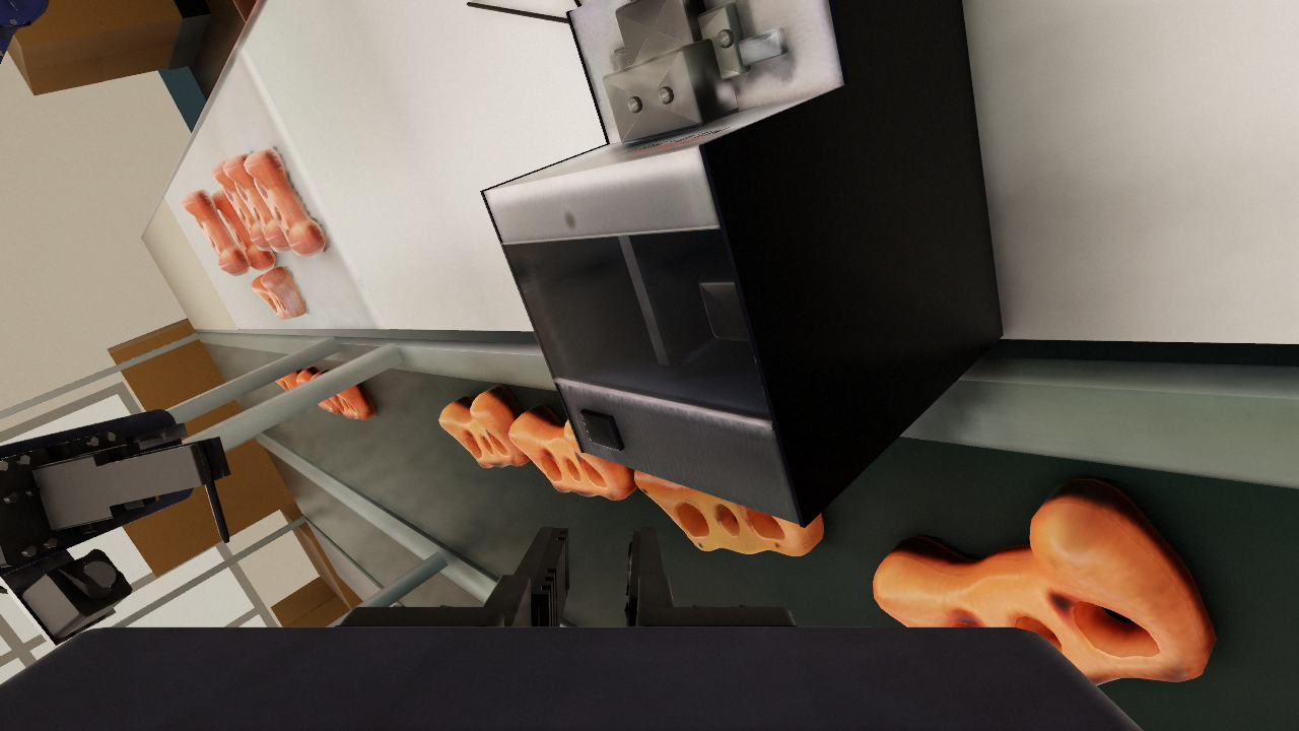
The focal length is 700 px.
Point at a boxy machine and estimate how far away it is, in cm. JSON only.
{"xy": [817, 286], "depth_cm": 21.2}
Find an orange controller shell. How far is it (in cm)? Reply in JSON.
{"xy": [311, 240], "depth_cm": 91.7}
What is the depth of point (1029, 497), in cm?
32.7
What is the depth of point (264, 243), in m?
1.074
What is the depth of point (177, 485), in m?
0.260
